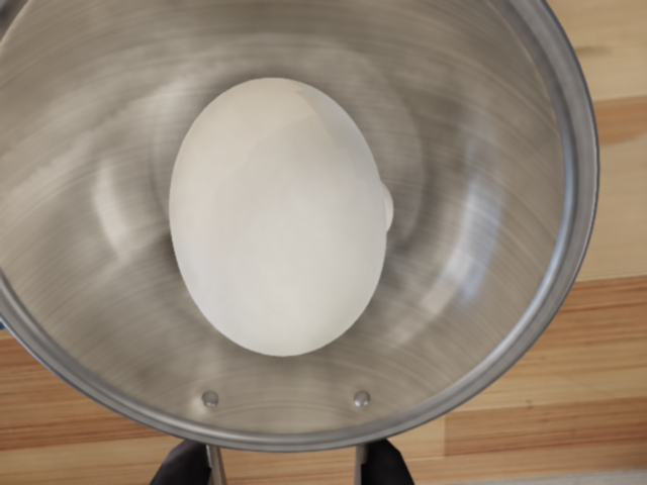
From the camera, how far is the white ovoid at (242,189)?
A) 8.0 inches
B) 4.3 inches
C) 2.3 inches
C) 2.3 inches
How far are the surface at (154,147) and the white ovoid at (242,189) from each other?
A) 3.5 inches
B) 7.7 inches
C) 1.6 inches
C) 1.6 inches
The surface at (436,163) is less than 2 inches from camera, true?
A) Yes
B) No
B) No
Quick one: the surface at (444,275) or the surface at (233,313), which is farther out from the camera?
A) the surface at (444,275)
B) the surface at (233,313)
A) the surface at (444,275)
At what distance from the camera does the surface at (430,313) appear?
A) 3.9 inches
B) 0.8 inches
C) 1.8 inches
A) 3.9 inches
What distance separates the surface at (296,444) from the camera?
A) 7.5 inches
B) 3.7 inches
B) 3.7 inches
Tell me how far into the scene the surface at (52,225) sits, measured from the camera.
A) 1.8 inches
B) 3.2 inches
B) 3.2 inches
